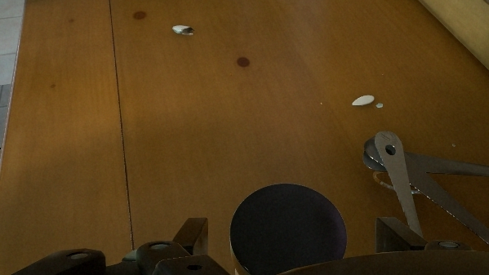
viewer distance to the pumpkin seed located at 370,99 (cm): 33.8
the steel measuring cups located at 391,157 forward offset from the fingertips along the gripper's axis (cm): 9.1
Euclidean distance to the spot at pixel 322,89 from fingertips (cm): 20.7
